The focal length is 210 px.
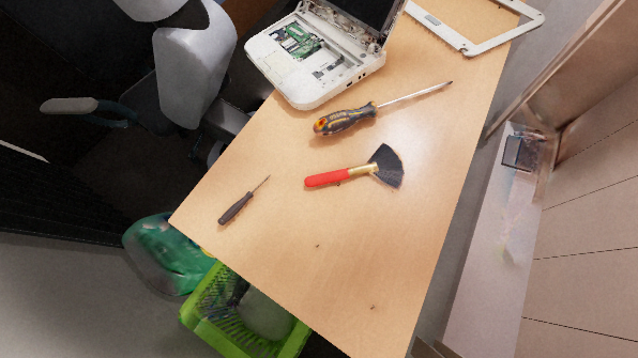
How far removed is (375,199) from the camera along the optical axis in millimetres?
303

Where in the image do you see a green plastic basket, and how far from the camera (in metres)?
(291, 342), 0.594 metres

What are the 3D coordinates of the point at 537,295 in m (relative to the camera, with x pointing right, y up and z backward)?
(0.312, -0.166, -0.297)

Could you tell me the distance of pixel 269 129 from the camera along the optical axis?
390 mm

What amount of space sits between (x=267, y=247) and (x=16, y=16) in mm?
1423

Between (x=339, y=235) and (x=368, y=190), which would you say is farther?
(x=368, y=190)

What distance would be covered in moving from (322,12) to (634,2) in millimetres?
457

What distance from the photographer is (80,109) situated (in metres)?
0.818

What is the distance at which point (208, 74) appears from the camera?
542mm

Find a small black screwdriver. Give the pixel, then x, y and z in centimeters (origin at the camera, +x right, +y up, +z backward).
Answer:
(227,215), at (-13.5, -5.4, -31.0)

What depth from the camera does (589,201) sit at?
0.286 meters

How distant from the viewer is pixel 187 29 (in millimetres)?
485

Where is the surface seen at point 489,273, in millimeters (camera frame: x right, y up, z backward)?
(275, -152, -337)

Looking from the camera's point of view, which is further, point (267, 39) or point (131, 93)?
point (131, 93)

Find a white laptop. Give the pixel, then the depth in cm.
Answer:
(309,53), 45.9 cm

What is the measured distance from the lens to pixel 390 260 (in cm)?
26.6

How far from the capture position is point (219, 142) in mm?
1072

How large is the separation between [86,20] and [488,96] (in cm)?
156.4

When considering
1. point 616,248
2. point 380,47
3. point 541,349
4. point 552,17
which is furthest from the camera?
point 552,17

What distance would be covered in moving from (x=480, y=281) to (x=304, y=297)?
28.5cm

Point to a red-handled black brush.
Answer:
(384, 162)
